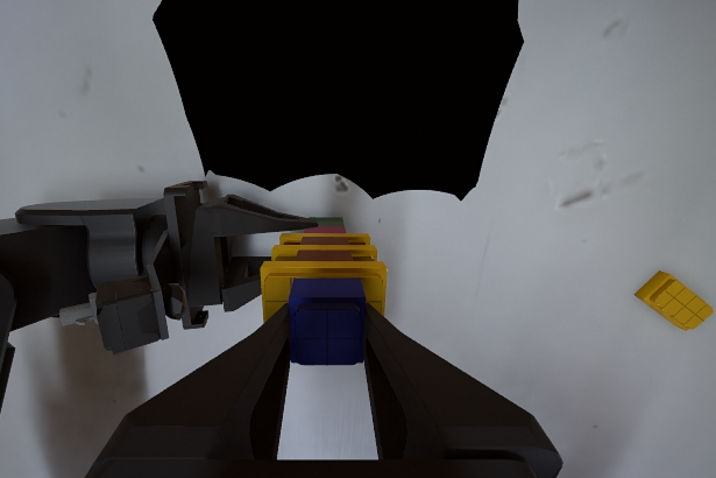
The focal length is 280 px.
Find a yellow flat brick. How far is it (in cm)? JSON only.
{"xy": [659, 293], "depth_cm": 26.6}
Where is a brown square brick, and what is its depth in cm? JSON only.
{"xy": [338, 255], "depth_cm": 15.8}
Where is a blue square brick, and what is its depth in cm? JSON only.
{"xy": [330, 318], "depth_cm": 11.1}
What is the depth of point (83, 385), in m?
0.311
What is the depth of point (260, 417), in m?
0.094
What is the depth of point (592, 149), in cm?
24.5
